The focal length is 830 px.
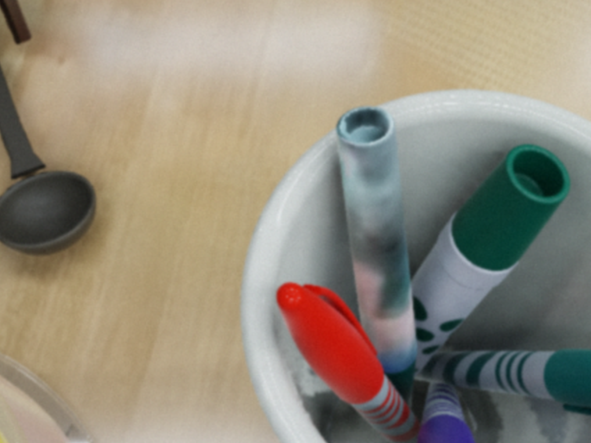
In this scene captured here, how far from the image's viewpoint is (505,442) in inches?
9.57

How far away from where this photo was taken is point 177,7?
0.346 m

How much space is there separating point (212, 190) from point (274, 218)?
15.5 centimetres

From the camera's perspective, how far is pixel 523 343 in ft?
0.743

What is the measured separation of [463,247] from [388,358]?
38 mm

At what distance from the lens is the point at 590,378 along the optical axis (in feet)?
0.515

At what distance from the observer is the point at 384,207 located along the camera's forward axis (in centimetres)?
16.3

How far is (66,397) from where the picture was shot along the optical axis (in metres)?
0.276

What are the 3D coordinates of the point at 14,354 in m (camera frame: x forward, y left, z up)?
(0.282, 0.093, -0.045)

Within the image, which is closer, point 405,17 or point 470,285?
point 470,285

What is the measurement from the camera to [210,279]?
0.967ft

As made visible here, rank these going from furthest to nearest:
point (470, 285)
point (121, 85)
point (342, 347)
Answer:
point (121, 85) > point (470, 285) > point (342, 347)

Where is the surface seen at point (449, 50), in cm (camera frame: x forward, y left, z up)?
(34.0, -6.4, 7.0)

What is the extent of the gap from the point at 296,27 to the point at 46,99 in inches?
4.05

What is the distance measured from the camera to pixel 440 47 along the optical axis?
0.341m

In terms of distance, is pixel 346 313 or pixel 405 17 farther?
pixel 405 17

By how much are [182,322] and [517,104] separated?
0.513 feet
